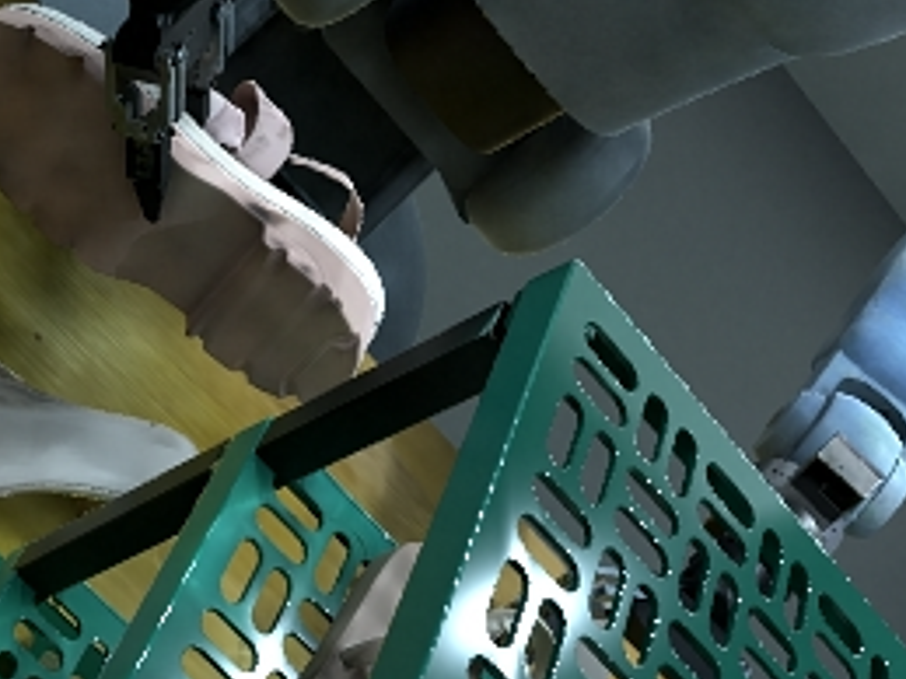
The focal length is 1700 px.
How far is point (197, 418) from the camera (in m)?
1.133
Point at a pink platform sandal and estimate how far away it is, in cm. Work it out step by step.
Pixel: (229, 285)
Edge pixels: (105, 272), (244, 80)
Apparent size = sqrt((244 - 105)^2 + (272 - 80)^2) = 237 px
Physical size: about 13.8 cm
Depth = focal length * physical size / apparent size = 1700 * 13.8 / 237 = 99.0 cm
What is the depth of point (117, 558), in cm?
85.8
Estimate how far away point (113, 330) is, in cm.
111.0
